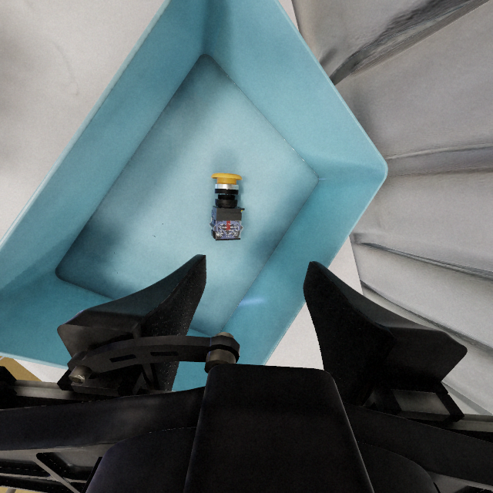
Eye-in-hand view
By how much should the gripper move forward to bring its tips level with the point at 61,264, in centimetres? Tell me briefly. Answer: 6.4 centimetres ahead.
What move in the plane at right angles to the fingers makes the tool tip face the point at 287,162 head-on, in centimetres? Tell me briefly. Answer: I'd say 4.3 centimetres to the right and 4.4 centimetres up.
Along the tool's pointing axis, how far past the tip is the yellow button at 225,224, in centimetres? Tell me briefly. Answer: 11.5 centimetres along the approach axis.
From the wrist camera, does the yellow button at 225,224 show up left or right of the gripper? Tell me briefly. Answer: Hmm, left.
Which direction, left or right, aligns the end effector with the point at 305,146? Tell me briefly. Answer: I'm going with right.
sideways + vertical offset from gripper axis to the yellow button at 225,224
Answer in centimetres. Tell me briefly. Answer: You'd move 3.8 centimetres to the left and 1.7 centimetres down.
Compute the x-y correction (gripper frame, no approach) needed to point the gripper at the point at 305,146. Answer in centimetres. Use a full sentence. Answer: The gripper should go 6.3 centimetres to the right and 6.5 centimetres up.
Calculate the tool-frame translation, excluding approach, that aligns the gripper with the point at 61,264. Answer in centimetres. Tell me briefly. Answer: Shift 21.1 centimetres to the left and 4.6 centimetres down.
